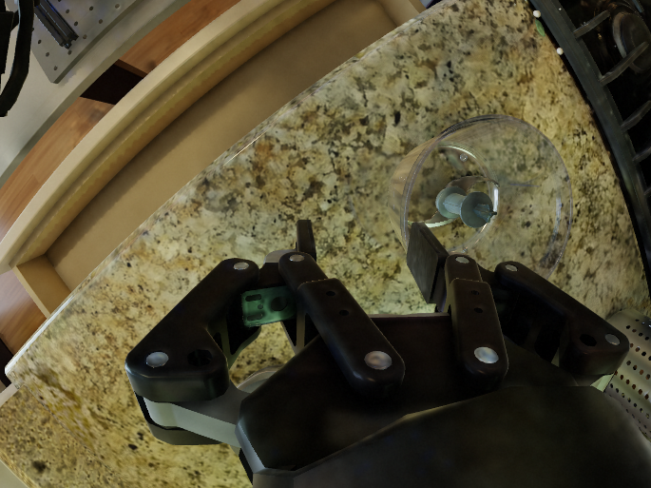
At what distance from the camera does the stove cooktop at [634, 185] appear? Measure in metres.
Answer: 0.323 m.
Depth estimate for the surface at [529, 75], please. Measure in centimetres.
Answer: 30.6 cm.
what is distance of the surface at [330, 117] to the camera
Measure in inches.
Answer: 12.0 in.
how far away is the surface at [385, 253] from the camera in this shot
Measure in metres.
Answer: 0.335 m.
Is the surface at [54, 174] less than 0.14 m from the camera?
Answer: No.
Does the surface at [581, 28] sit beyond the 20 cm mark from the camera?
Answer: Yes.
